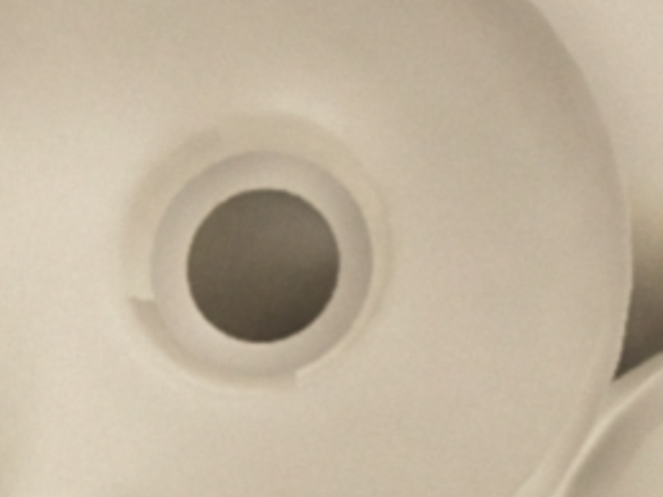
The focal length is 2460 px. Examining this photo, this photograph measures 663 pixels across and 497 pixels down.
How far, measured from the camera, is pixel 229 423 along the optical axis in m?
0.185

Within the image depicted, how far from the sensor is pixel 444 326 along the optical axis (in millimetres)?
186

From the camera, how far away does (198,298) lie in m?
0.237

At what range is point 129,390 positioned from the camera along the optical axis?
185mm

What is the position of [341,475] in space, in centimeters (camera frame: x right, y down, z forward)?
(0.1, 1.7, 18.5)

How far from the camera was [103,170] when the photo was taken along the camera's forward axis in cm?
18.7

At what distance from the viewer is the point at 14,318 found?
0.610 feet

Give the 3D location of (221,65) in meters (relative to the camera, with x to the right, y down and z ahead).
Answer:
(-0.008, -0.014, 0.188)

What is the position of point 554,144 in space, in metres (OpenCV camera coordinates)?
(0.017, -0.008, 0.188)

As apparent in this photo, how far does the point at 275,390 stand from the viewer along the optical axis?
0.612 feet

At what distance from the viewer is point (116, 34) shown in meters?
0.188

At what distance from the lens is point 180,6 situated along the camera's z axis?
188mm
